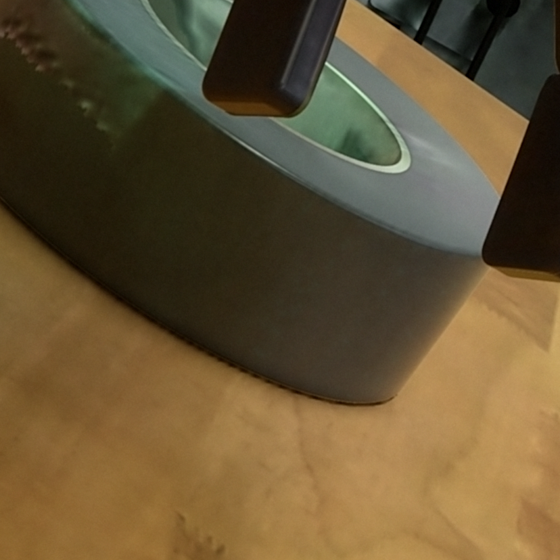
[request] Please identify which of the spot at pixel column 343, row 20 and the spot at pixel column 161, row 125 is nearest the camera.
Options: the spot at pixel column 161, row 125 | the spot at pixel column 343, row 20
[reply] the spot at pixel column 161, row 125
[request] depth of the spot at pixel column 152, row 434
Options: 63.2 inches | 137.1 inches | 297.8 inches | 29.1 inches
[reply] 29.1 inches
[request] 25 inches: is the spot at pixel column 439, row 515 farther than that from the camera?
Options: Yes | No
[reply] Yes
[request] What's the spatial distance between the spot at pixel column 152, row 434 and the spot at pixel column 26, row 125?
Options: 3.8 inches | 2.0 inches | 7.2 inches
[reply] 3.8 inches
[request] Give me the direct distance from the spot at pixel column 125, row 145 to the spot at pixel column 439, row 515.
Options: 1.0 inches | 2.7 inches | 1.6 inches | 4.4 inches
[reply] 4.4 inches
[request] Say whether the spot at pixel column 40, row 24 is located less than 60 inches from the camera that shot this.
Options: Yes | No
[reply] Yes
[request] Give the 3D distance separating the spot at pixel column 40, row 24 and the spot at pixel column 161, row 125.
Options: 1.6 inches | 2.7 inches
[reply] 1.6 inches
